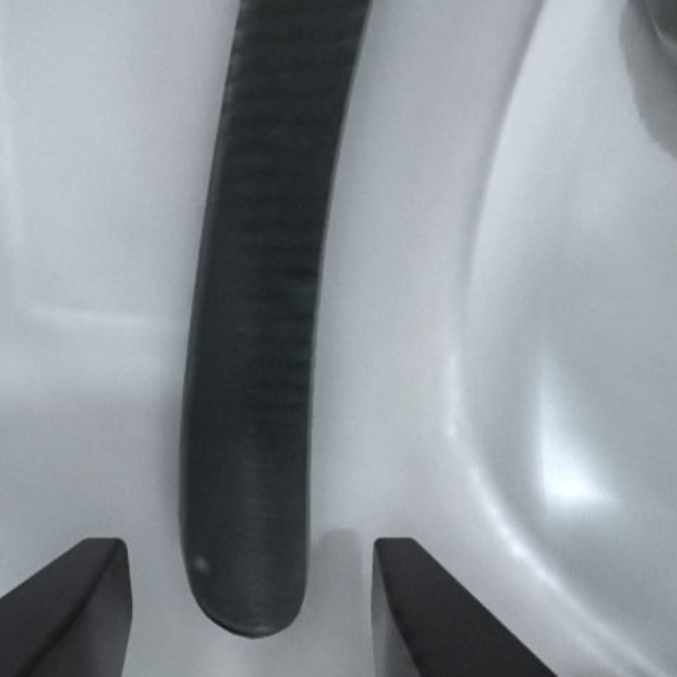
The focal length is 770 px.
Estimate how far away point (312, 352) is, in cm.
8.8
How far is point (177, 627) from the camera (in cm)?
11.0
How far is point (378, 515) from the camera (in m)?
0.097
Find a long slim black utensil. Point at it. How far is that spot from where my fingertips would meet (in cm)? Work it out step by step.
Where the fingertips would meet: at (251, 580), depth ≈ 8.2 cm
Long slim black utensil: at (246, 377), depth ≈ 8.9 cm
Forward = object depth - fingertip depth = 8.9 - 8.2 = 0.7 cm
Right of the fingertips ≈ -0.1 cm
Down from the fingertips ≈ -2.2 cm
Total distance = √(forward² + right² + down²) = √(0.7² + (-0.1)² + (-2.2)²) = 2.3 cm
